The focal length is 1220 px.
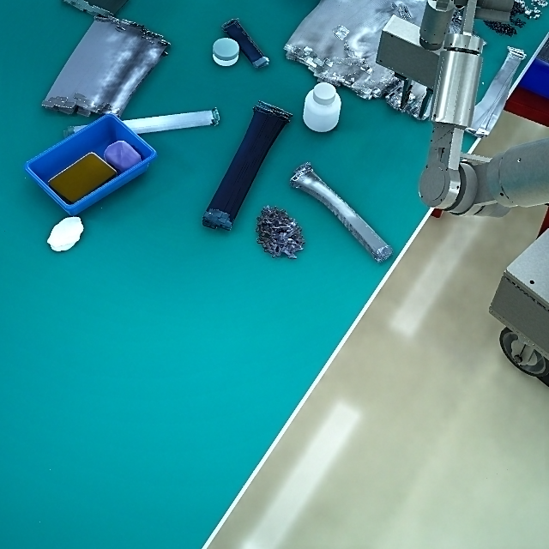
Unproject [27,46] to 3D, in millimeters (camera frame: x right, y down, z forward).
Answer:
(-470, -434, 2320)

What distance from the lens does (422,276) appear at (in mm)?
3026

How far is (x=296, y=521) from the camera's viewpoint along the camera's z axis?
266.0 centimetres

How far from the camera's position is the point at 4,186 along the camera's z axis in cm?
214.1

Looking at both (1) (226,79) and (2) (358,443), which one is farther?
(2) (358,443)

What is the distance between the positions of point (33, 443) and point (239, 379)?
0.341 m

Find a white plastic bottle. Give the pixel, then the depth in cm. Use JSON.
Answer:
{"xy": [313, 115], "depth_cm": 221.7}

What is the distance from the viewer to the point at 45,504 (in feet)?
6.006

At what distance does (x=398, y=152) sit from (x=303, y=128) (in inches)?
7.15

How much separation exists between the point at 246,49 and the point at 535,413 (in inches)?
44.31

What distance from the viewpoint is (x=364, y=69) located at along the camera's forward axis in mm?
2304

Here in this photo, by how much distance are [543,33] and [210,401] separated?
1.053 meters

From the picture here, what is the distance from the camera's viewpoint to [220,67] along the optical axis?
7.625 ft

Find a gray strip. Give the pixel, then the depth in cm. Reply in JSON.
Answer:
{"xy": [511, 63], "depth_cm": 236.5}

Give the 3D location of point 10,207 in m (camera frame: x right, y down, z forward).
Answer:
(-0.459, -0.117, 2.118)

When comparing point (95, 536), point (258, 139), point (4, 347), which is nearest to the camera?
point (95, 536)

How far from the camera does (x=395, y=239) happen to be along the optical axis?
213.4 cm

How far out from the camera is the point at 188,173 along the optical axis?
218.3 cm

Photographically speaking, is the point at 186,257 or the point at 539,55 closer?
the point at 186,257
